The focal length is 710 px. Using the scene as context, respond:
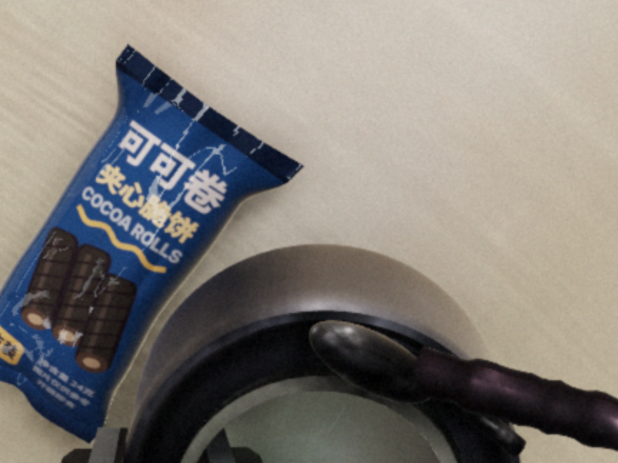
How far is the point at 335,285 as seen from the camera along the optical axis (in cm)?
13.9

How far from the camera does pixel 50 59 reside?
22.7 cm

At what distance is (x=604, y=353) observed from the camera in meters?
0.24

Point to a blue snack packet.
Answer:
(109, 260)

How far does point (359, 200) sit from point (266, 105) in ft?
0.14

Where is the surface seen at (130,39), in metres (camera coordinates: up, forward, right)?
(0.066, 0.227, -0.057)

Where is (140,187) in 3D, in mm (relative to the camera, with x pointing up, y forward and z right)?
(13, 202, -48)

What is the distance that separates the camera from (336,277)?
144 millimetres

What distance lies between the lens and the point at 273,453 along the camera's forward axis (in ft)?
0.58

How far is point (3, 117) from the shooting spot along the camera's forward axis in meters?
0.23

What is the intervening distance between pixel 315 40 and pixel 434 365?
5.52 inches

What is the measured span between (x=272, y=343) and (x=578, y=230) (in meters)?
0.15

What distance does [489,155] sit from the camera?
230 mm

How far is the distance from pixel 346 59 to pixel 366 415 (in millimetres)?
115

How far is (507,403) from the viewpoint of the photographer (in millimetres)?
111
